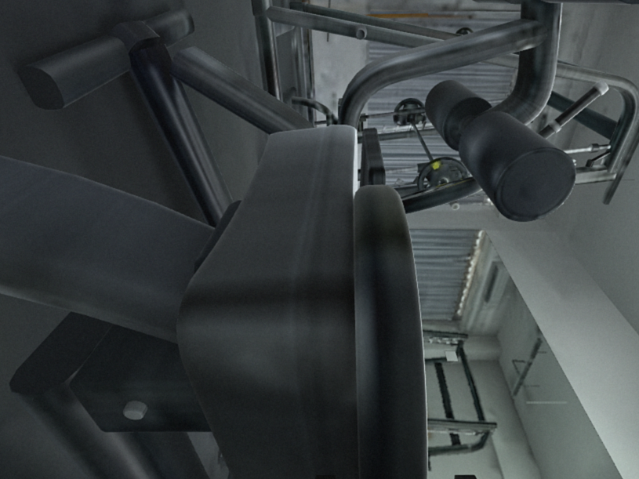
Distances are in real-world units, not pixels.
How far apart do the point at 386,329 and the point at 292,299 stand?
4.6 centimetres

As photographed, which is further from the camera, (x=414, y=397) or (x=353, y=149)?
(x=353, y=149)

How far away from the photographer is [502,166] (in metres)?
0.61

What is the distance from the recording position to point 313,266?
0.17 metres

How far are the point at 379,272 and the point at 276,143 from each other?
8.64 inches

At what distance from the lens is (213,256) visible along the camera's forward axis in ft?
0.64

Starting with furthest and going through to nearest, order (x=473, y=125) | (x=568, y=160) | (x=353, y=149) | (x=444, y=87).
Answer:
(x=444, y=87) → (x=473, y=125) → (x=568, y=160) → (x=353, y=149)

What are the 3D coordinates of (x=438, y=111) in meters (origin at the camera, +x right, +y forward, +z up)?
(0.335, 1.005, 0.360)

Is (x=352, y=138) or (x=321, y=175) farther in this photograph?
(x=352, y=138)

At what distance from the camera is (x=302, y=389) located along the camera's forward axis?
160mm

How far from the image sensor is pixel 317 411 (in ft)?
0.54

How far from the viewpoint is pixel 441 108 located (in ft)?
3.24

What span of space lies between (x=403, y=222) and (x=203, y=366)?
109 mm

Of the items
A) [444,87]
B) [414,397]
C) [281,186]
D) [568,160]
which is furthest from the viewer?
[444,87]

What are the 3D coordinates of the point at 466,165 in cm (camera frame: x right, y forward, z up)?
(33.0, 78.9, 16.6)

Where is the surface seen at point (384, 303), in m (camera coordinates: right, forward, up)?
(0.024, 0.133, -0.024)

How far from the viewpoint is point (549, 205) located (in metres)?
0.63

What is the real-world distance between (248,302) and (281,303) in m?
0.01

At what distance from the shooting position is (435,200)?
794 mm

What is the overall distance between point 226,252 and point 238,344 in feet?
0.19

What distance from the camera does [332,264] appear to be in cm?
16.8

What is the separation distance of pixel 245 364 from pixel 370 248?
0.242ft
